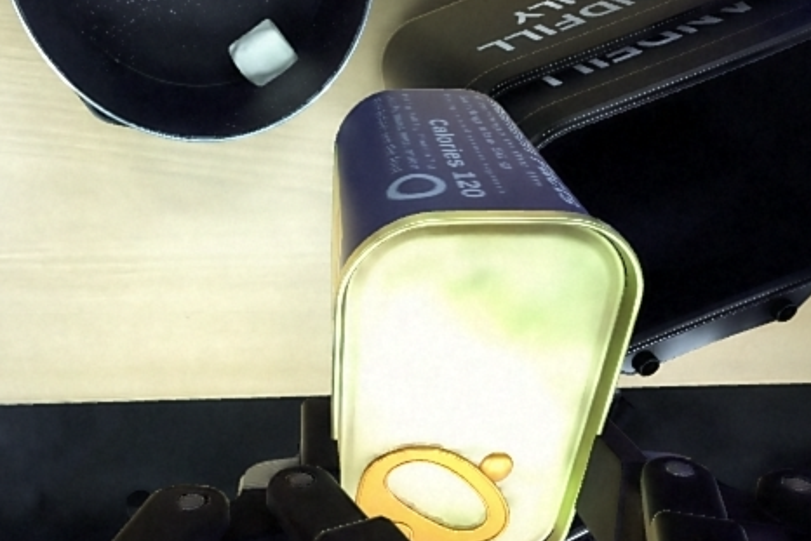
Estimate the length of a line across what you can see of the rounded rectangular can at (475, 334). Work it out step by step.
True size ≈ 5.7 cm
Endpoints: (332, 334), (631, 334)
Apparent size = 631 − 332 = 299 px
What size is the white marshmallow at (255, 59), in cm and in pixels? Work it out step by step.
True size ≈ 3.0 cm
Endpoints: (240, 71), (284, 38)
Apparent size = √((284 − 240)² + (71 − 38)²) = 55 px
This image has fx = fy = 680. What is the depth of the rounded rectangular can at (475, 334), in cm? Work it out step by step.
Depth = focal length × true size ÷ apparent size = 680 × 5.7 ÷ 299 = 13.0 cm
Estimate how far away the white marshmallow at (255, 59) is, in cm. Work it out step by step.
Depth = focal length × true size ÷ apparent size = 680 × 3.0 ÷ 55 = 37.1 cm
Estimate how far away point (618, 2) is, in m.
0.313
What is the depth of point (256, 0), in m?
0.384
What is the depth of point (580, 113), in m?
0.235
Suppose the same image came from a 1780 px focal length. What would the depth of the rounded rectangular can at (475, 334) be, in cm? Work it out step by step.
Depth = focal length × true size ÷ apparent size = 1780 × 5.7 ÷ 299 = 33.9 cm
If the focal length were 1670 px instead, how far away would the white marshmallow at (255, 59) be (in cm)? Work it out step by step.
Depth = focal length × true size ÷ apparent size = 1670 × 3.0 ÷ 55 = 91.1 cm
